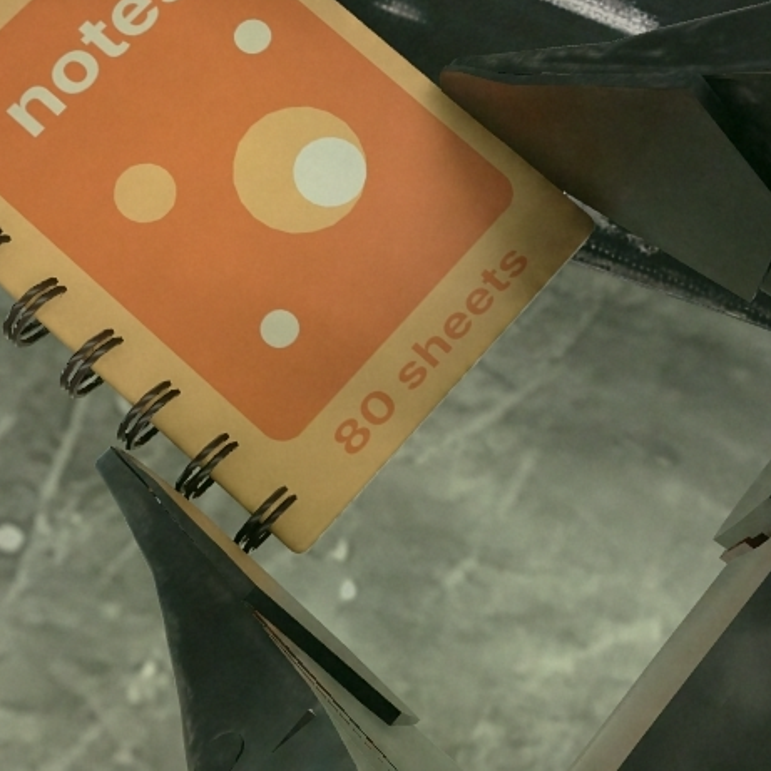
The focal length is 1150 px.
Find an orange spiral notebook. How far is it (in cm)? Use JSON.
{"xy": [263, 298], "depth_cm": 18.7}
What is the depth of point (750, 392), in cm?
32.6
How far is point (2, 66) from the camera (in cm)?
19.3
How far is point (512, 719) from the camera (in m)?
0.307
